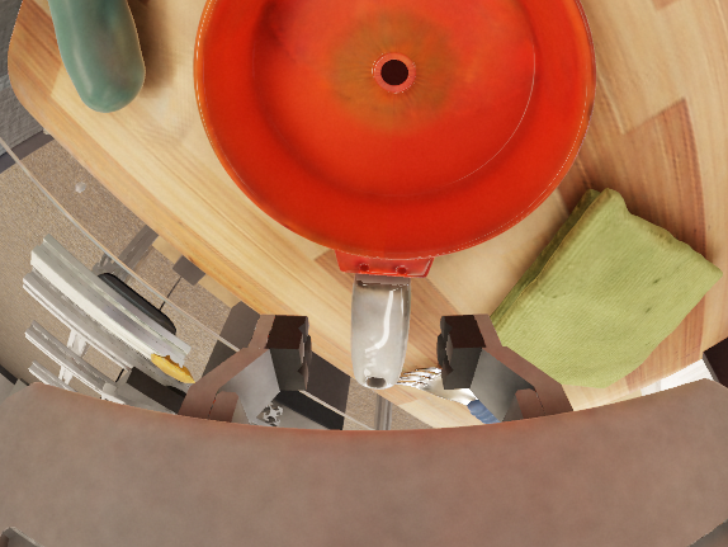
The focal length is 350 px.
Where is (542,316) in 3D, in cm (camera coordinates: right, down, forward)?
(7.0, 1.7, 12.6)

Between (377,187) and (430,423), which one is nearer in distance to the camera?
(377,187)

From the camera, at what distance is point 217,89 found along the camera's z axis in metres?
0.071

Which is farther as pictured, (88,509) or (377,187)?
(377,187)

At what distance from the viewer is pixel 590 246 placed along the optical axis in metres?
0.102

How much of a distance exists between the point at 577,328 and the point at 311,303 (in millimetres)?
116

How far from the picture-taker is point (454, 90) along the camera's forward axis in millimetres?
83

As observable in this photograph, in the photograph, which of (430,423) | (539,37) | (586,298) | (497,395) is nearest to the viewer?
(539,37)

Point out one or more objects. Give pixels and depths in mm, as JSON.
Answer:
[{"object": "green cloth", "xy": [585, 311], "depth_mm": 120}, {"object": "red pot", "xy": [448, 98], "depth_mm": 85}]

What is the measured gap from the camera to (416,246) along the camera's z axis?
0.304 feet

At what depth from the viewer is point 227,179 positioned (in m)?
0.113

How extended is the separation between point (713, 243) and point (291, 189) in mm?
180

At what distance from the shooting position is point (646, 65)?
67mm

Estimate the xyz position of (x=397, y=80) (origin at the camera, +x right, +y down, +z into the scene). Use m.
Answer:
(0.009, -0.052, 0.084)

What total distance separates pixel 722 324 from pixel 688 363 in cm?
4.2

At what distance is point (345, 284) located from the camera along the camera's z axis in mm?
142

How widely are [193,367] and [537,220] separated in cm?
152.6

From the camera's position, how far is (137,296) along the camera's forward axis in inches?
7.87
